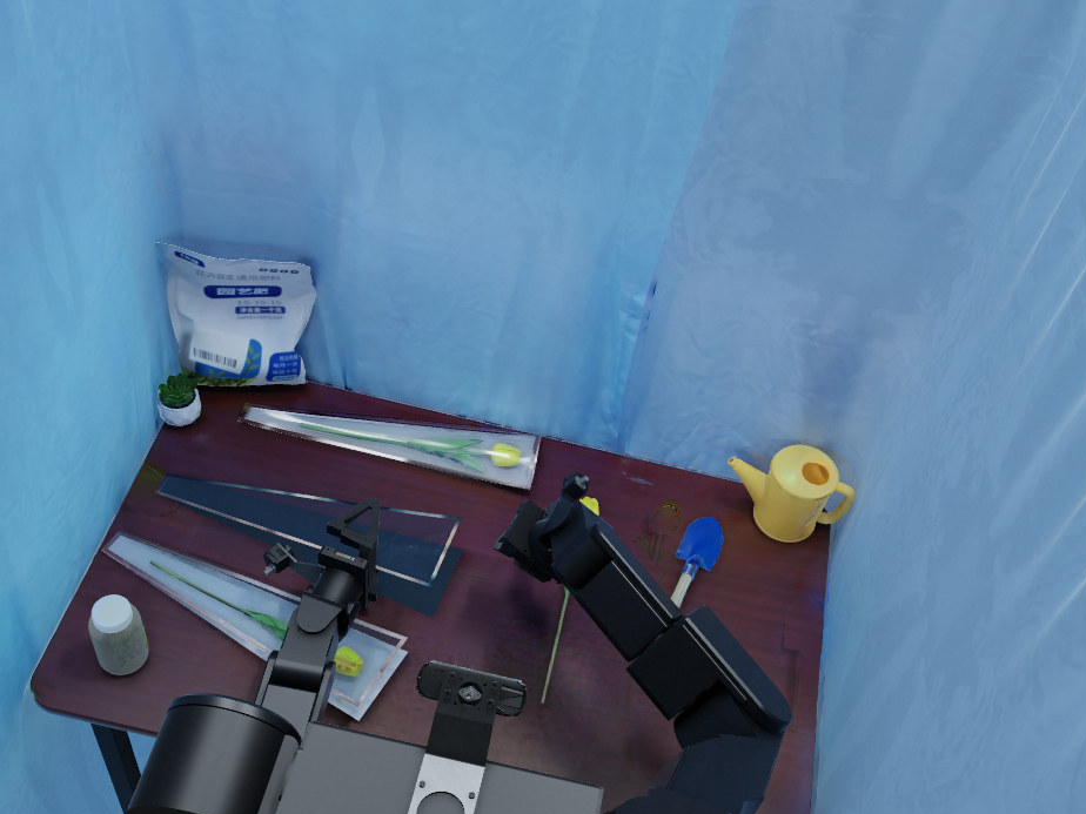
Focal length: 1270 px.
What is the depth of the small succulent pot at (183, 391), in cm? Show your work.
True size ≈ 7.7 cm
Edge pixels: (179, 373), (179, 426)
Size in pixels = 426 − 373 = 53 px
Distance = focal length × true size / size in pixels = 1270 × 7.7 / 53 = 184.5 cm
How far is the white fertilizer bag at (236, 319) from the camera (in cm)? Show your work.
True size ≈ 19.3 cm
Edge pixels: (169, 312), (305, 327)
Size in pixels = √((305 − 169)² + (327 − 312)²) = 137 px
Distance = focal length × true size / size in pixels = 1270 × 19.3 / 137 = 178.9 cm
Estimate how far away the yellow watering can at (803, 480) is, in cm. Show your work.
True size ≈ 13.3 cm
Edge pixels: (754, 504), (835, 466)
Size in pixels = √((835 − 754)² + (504 − 466)²) = 89 px
Distance = focal length × true size / size in pixels = 1270 × 13.3 / 89 = 189.8 cm
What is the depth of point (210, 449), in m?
1.846
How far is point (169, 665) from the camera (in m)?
1.630
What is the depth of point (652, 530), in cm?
187.8
